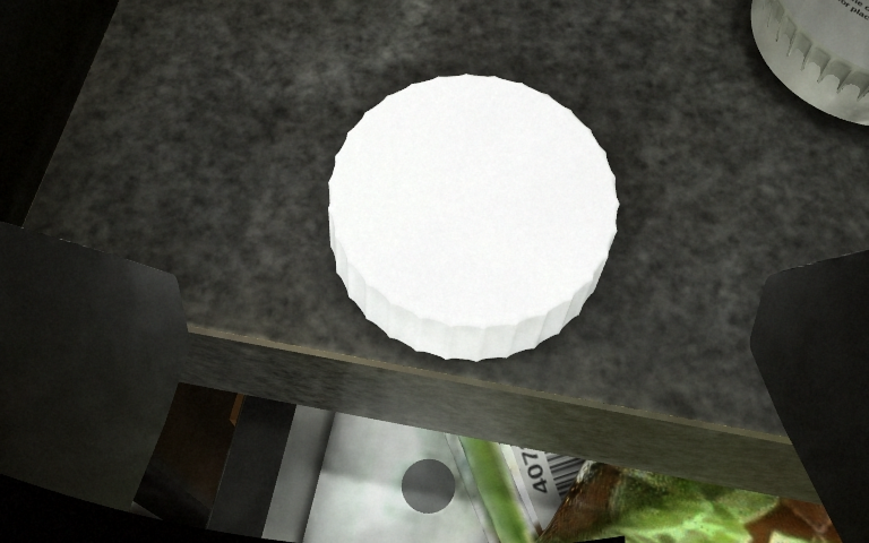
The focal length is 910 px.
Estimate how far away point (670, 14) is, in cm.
19.6
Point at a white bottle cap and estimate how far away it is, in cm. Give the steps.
Pixel: (441, 204)
Opposite edges: (328, 207), (616, 228)
Apparent size = √((616 − 328)² + (228 − 207)²) = 289 px
True size ≈ 5.0 cm
Distance = focal length × true size ÷ apparent size = 910 × 5.0 ÷ 289 = 15.7 cm
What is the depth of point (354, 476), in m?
0.276
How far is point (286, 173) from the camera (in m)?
0.179
